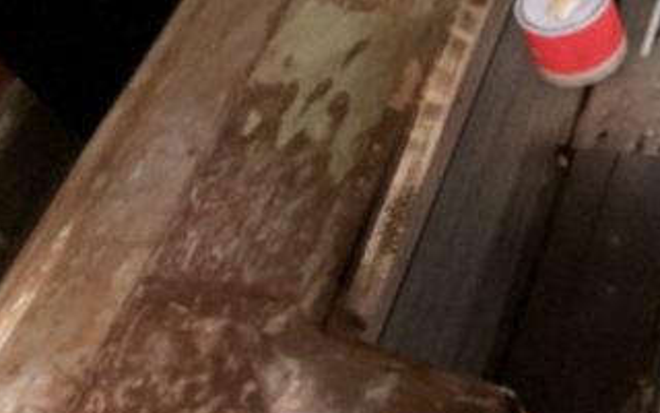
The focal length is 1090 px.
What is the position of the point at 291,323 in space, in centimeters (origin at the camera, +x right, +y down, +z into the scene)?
(-2.0, 6.1, 58.3)

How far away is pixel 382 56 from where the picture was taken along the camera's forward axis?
68.9 cm

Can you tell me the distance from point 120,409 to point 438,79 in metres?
0.27

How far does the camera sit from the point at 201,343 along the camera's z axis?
608mm

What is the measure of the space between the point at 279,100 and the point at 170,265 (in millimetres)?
133

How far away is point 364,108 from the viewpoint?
0.67 metres

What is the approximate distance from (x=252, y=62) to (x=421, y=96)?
15.7cm

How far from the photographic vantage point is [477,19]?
2.392ft

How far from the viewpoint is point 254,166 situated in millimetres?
684

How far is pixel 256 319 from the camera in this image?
598 mm

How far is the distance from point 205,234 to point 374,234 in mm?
111

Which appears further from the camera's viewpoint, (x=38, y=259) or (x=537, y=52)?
(x=537, y=52)

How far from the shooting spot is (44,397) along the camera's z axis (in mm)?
652

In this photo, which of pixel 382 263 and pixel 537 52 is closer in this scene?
pixel 382 263

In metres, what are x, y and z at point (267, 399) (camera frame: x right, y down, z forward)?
(-0.032, 0.096, 0.559)

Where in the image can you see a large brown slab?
(248, 234)

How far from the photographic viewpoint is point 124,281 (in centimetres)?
68.0

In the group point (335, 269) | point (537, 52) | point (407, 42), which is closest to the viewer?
point (335, 269)
